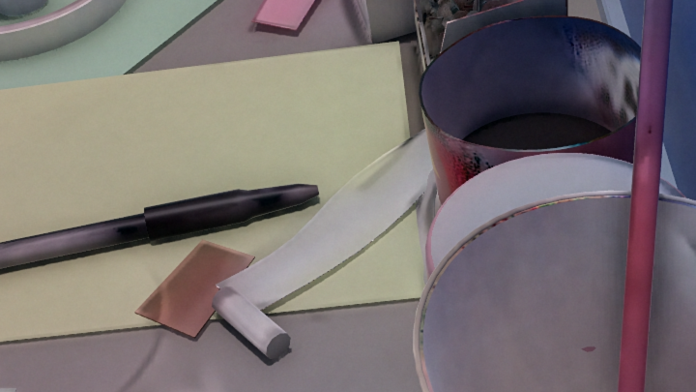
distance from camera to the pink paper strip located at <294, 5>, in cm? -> roughly 45.7 centimeters
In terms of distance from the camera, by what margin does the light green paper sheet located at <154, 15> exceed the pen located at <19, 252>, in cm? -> roughly 10.4 centimeters
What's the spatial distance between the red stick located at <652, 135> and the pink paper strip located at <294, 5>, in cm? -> roughly 24.9 centimeters
